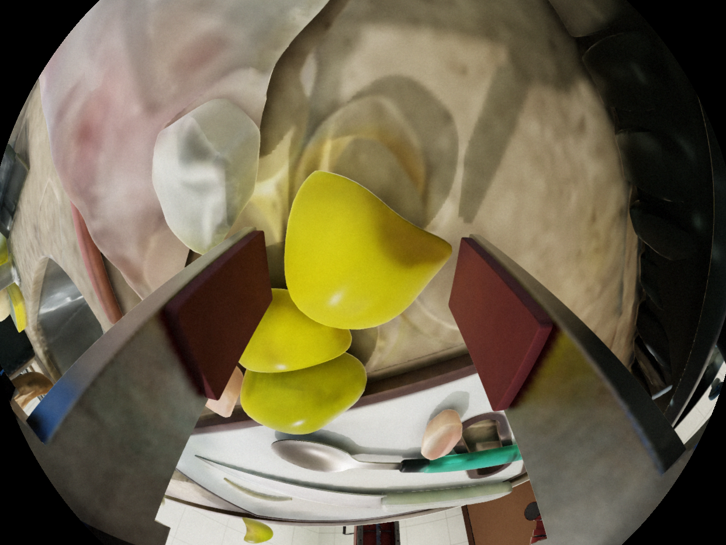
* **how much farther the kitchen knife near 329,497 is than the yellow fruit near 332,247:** 112 millimeters
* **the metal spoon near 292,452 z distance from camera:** 136 millimeters
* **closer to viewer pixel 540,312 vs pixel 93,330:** pixel 540,312
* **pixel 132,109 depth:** 41 millimeters
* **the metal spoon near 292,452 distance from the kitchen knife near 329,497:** 89 millimeters
